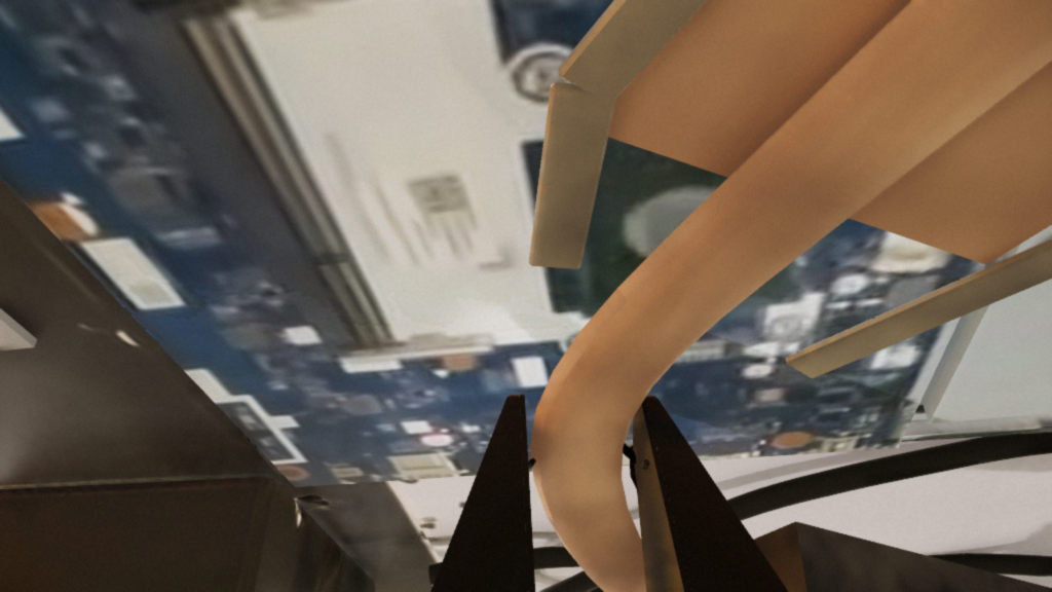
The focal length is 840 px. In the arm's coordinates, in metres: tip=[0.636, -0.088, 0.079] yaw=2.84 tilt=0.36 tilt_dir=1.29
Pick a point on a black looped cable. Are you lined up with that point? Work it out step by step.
Black looped cable: at (968, 447)
Going straight down, the gripper lands at: (571, 144)
Gap right in the image ≈ 0.098 m
Gap up in the image ≈ -0.105 m
Image right, in the arm's axes = (cos(yaw), sin(yaw)) = (cos(2.84), sin(2.84)) = (-0.955, 0.297)
Image up, in the arm's axes = (-sin(yaw), cos(yaw)) = (-0.297, -0.955)
Move = gap right × image right + gap up × image up = 0.098 × (-0.955, 0.297) + (-0.105) × (-0.297, -0.955) = (-0.062, 0.129) m
Goal = tip + move = (0.636, -0.088) + (-0.062, 0.129) = (0.574, 0.041) m
Length of the move = √((-0.062)² + 0.129²) = 0.143 m
Lined up (within 0.02 m)? 0.143 ≥ 0.02, so no
